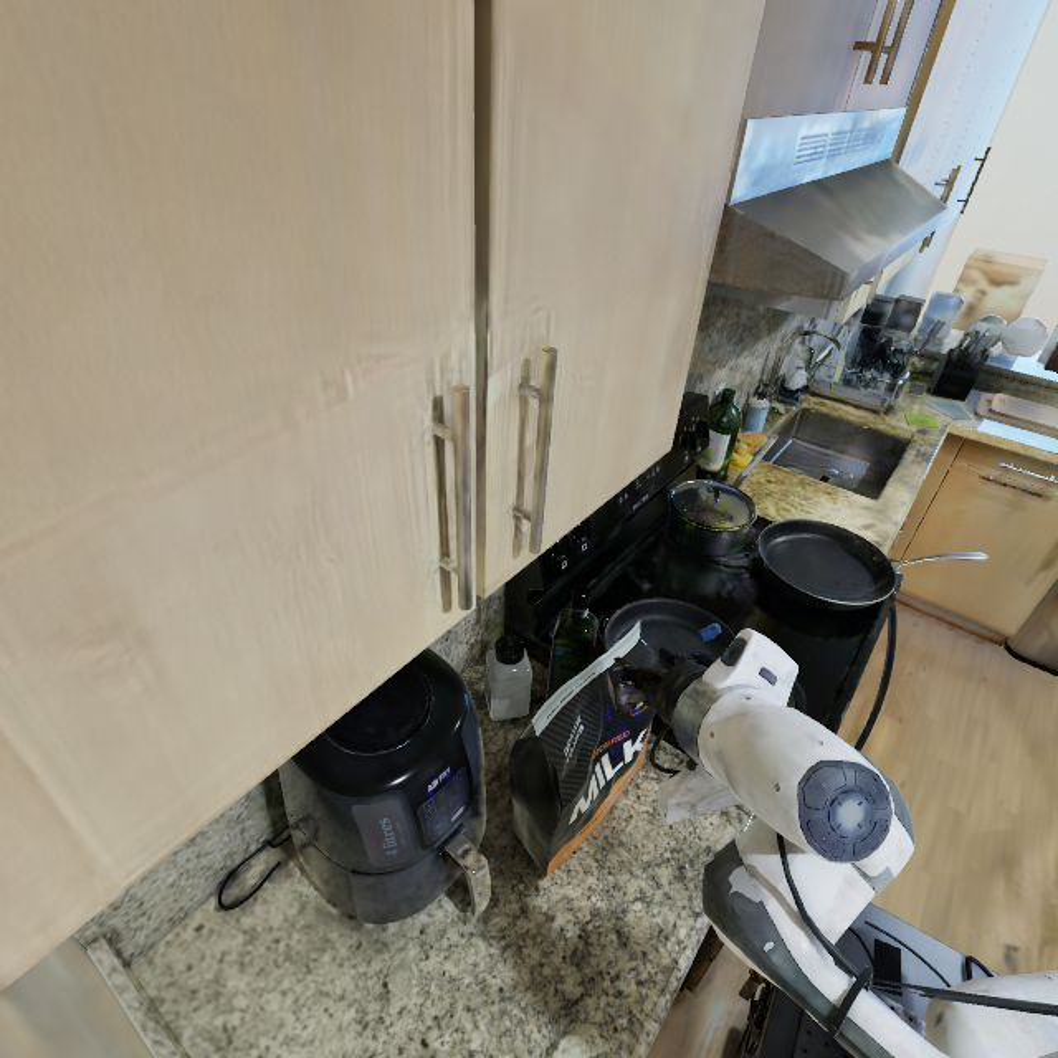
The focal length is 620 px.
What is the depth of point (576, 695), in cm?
90.3
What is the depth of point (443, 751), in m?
0.797
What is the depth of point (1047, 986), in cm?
60.5
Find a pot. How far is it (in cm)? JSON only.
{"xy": [711, 538], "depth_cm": 148.7}
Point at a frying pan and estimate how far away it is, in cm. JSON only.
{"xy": [809, 551], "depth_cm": 156.6}
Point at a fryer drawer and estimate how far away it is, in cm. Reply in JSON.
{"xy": [445, 867], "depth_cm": 88.4}
